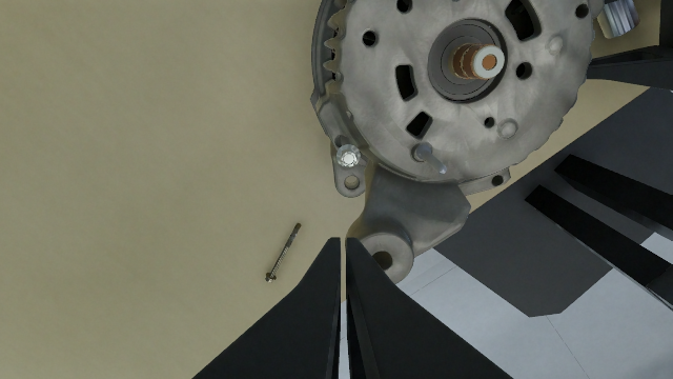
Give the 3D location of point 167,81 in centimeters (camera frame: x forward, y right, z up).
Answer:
(27.7, -12.9, 8.3)

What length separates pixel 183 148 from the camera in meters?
0.296

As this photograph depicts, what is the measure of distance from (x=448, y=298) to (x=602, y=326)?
0.606m

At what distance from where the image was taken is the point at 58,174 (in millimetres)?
299

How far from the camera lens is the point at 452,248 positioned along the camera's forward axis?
0.918 metres

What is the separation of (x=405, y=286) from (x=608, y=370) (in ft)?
3.019

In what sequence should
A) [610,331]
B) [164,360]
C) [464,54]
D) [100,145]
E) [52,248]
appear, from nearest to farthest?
[464,54] < [100,145] < [52,248] < [164,360] < [610,331]

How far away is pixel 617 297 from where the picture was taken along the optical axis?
4.233ft

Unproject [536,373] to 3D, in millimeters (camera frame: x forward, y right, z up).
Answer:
(1404, 777, -711)

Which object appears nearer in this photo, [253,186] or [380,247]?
[380,247]

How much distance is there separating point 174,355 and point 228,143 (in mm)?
233

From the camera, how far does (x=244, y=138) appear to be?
0.295m

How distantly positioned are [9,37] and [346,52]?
0.880 feet

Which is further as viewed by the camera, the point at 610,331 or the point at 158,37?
the point at 610,331

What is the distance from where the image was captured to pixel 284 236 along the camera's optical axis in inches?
12.89

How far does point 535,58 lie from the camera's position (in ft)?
0.521

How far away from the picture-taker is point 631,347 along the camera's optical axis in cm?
137.7
